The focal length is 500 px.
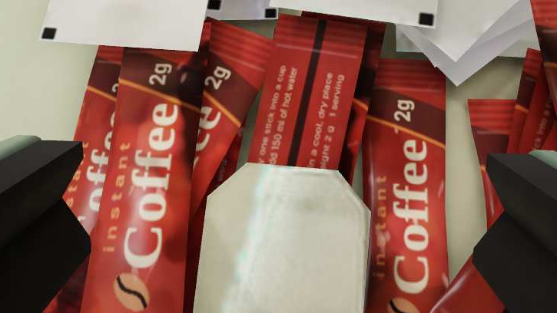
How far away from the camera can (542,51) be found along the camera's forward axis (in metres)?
0.128

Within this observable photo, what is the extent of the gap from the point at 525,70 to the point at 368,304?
3.23 inches

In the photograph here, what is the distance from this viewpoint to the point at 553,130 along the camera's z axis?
0.127 metres

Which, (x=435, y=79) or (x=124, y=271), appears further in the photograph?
(x=435, y=79)

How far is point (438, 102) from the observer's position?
0.498ft

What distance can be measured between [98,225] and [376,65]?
0.087m

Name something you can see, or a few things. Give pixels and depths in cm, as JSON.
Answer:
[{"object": "coffee stick", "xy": [302, 125], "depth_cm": 13.1}]

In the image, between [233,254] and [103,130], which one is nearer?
[233,254]

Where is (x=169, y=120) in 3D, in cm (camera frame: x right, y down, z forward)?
(-2.9, -1.0, 13.4)

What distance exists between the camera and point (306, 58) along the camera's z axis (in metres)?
0.139

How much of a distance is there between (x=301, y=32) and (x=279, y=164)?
1.58 inches

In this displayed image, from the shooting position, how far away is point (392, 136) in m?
0.148

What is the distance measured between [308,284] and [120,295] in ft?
0.149

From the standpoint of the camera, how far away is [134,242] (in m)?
0.124

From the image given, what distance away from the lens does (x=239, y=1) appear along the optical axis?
168 mm

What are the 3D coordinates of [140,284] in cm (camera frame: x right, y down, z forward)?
(-3.3, 3.1, 12.1)

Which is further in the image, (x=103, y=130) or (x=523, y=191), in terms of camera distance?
(x=103, y=130)

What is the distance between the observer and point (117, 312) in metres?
0.121
